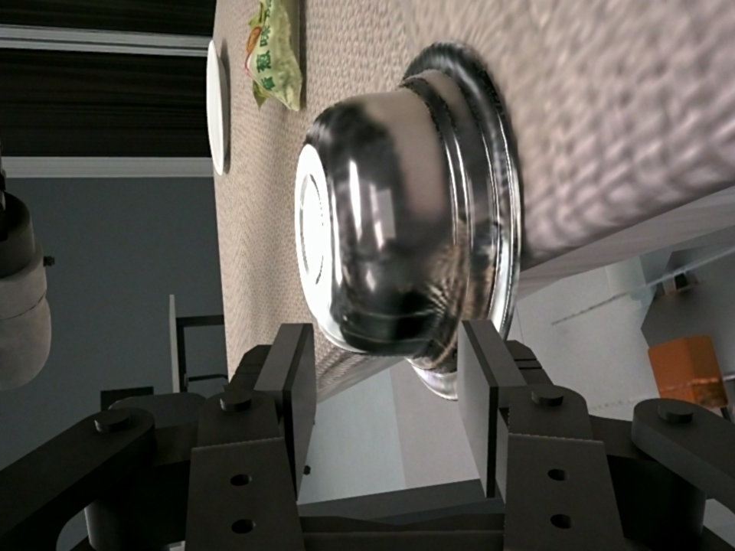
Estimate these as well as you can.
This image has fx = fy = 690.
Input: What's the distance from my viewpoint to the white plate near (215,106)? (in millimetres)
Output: The white plate near (215,106) sits about 1015 millimetres away.
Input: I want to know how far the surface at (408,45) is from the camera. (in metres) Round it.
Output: Estimated at 0.28 metres.
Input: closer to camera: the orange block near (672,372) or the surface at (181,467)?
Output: The surface at (181,467) is in front.
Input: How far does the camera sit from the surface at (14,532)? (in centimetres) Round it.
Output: I'd estimate 8 centimetres.
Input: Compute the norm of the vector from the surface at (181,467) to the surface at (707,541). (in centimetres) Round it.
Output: ~8 centimetres
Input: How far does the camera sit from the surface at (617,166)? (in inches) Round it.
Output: About 6 inches from the camera.
